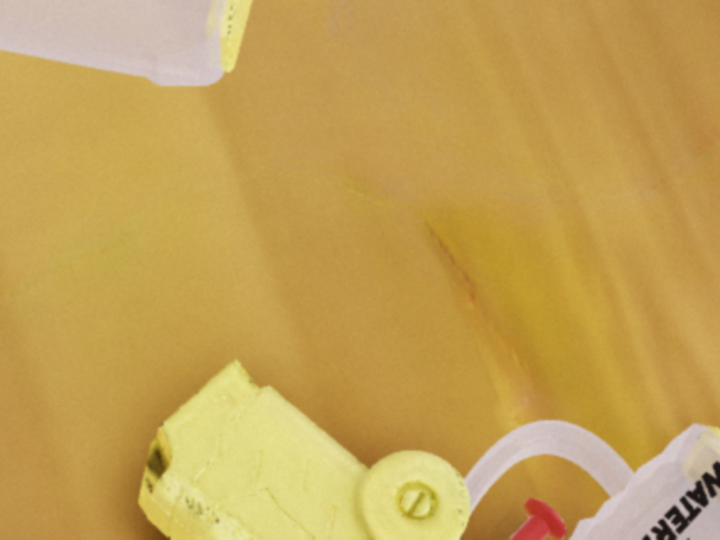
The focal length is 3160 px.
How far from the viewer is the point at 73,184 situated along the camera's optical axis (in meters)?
0.653

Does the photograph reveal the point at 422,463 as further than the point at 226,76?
No

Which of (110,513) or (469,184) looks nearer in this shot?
(110,513)

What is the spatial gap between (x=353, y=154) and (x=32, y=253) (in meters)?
0.071

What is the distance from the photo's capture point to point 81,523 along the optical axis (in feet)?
2.013

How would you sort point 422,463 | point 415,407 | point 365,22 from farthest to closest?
point 365,22, point 415,407, point 422,463

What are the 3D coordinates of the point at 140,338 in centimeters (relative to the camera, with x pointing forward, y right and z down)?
(63.5, -4.4, 1.4)

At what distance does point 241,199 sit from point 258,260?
15 mm

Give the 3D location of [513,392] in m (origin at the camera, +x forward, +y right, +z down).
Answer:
(0.635, 0.031, 0.025)

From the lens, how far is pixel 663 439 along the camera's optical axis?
631mm

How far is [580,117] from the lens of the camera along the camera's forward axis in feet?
2.197

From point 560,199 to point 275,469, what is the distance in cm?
10.4

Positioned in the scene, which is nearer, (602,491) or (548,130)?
(602,491)

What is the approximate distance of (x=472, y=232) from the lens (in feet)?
2.143

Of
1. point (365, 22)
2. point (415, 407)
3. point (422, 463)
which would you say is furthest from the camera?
point (365, 22)

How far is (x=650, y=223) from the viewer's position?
65.7 centimetres

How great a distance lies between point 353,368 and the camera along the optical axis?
0.635 m

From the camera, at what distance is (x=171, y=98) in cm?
66.5

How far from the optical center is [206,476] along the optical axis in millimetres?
587

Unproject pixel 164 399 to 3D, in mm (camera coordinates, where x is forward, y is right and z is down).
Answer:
(629, -39, 26)

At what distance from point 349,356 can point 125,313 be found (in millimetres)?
46

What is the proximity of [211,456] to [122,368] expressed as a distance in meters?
0.049

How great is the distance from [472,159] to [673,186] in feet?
0.139
